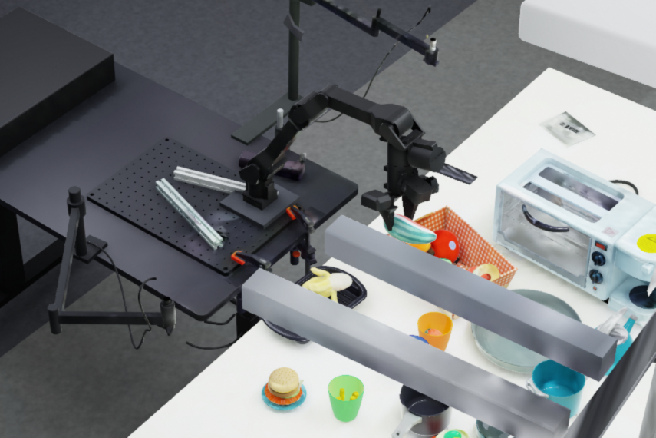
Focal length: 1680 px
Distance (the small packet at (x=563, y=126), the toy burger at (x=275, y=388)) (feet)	4
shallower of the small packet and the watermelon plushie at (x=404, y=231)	watermelon plushie
